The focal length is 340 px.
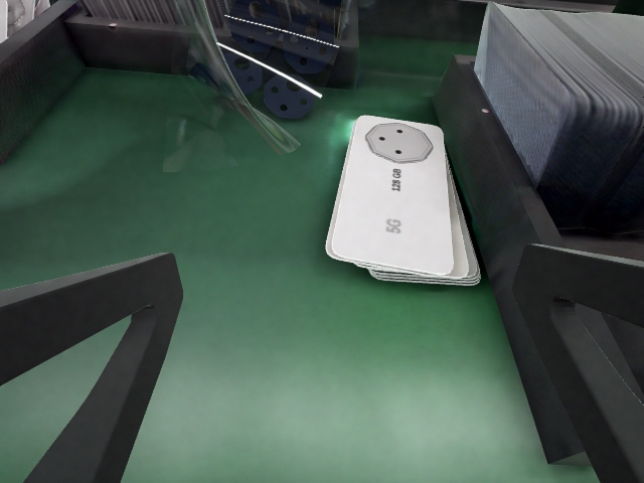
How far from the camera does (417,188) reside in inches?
9.88

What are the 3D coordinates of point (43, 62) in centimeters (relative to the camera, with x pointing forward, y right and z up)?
(31.7, -25.8, 16.6)

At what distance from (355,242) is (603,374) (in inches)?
6.08

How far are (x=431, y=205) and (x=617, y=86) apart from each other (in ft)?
0.396

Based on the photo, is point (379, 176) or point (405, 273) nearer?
point (405, 273)

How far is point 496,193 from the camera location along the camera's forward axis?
0.765ft

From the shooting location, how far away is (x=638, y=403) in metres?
0.064

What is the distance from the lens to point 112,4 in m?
0.350

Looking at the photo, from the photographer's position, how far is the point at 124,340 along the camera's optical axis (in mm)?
75

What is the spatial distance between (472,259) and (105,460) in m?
0.215

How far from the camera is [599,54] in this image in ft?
0.735

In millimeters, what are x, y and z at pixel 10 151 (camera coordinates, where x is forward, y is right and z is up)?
(280, -255, 74)

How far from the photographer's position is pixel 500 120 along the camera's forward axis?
0.895 feet

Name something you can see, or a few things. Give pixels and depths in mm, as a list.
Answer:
- clear film strip (246,69): 335 mm
- white card (416,217): 232 mm

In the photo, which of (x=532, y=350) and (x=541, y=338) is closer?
(x=541, y=338)

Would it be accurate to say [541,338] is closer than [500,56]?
Yes

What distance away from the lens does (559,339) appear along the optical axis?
73mm

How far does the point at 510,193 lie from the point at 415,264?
7.8 cm
